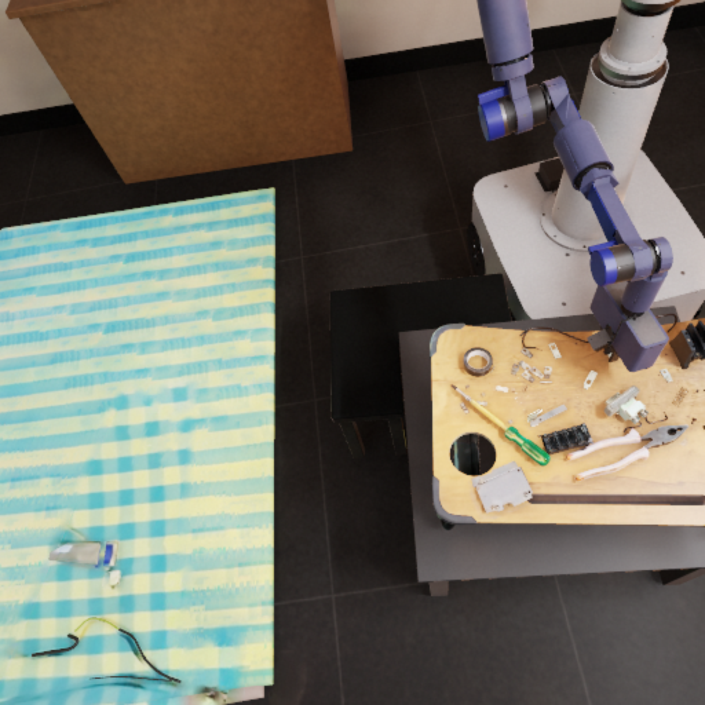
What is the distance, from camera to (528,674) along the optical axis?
57.91 inches

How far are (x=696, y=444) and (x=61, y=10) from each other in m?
2.157

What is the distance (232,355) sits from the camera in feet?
6.649

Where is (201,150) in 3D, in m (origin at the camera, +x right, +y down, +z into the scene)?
(-0.620, -0.829, 2.423)

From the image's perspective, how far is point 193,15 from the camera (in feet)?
6.372

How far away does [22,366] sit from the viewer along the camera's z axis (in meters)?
2.128

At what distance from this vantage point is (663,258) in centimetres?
82.8

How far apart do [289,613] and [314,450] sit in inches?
18.43

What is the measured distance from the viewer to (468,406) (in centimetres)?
109.6

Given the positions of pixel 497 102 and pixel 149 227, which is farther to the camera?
pixel 149 227

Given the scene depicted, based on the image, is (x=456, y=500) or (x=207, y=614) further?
(x=207, y=614)

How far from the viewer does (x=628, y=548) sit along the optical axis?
3.930 feet

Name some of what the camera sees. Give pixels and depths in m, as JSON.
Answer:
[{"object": "green screwdriver", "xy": [528, 449], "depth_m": 1.020}, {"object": "black ribbed block", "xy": [551, 439], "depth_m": 1.039}, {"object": "black tape roll", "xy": [489, 358], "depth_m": 1.115}, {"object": "grey metal cover plate", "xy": [497, 492], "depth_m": 1.005}, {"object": "black contactor housing", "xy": [686, 351], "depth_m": 1.046}, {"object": "pliers", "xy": [665, 437], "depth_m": 1.003}]

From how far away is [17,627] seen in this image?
1679 millimetres

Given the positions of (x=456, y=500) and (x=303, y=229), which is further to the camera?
(x=303, y=229)

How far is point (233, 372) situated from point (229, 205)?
0.772 meters

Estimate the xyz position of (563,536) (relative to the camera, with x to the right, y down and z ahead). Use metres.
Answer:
(0.440, 0.383, 1.226)

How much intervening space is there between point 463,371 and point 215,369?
3.637 feet
